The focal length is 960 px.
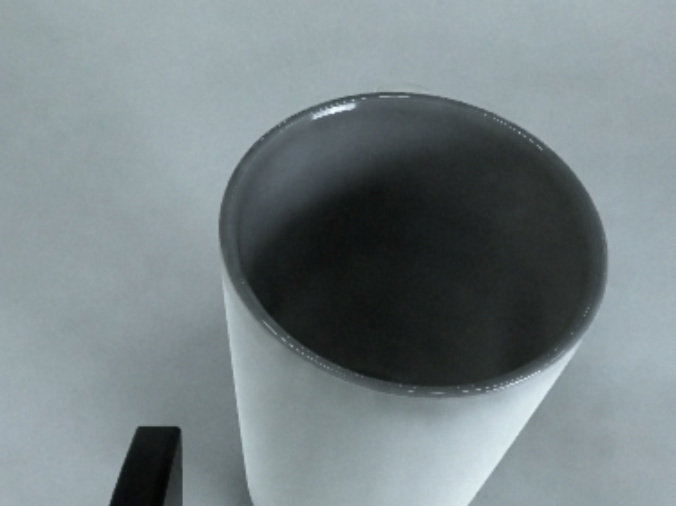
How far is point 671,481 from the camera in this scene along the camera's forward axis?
320 mm

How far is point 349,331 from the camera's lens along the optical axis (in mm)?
299

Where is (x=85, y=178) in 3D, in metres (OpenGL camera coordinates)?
(-0.100, 0.029, -0.377)

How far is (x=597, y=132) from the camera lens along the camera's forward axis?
41.9 cm

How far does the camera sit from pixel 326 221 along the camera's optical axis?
0.845 ft

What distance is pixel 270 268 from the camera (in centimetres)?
25.1

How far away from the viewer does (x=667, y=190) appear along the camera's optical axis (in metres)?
0.402

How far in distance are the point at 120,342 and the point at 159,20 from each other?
17.4 centimetres

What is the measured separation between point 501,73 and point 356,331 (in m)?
0.185

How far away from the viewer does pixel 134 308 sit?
13.46 inches

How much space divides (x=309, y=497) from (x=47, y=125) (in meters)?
0.221

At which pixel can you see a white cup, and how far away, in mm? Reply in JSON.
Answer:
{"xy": [382, 235], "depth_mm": 268}

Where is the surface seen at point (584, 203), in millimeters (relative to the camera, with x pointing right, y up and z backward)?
(55, 11, -218)

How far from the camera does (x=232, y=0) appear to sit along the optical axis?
1.484 feet

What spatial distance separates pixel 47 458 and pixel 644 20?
340 mm
